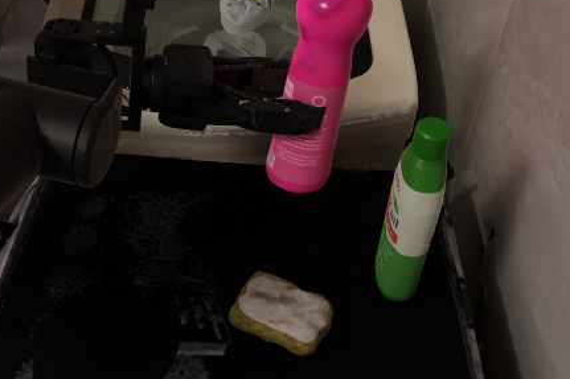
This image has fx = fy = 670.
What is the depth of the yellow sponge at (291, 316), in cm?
66.3
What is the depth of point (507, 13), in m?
0.836
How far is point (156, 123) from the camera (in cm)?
97.0
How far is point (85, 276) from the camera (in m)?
0.707
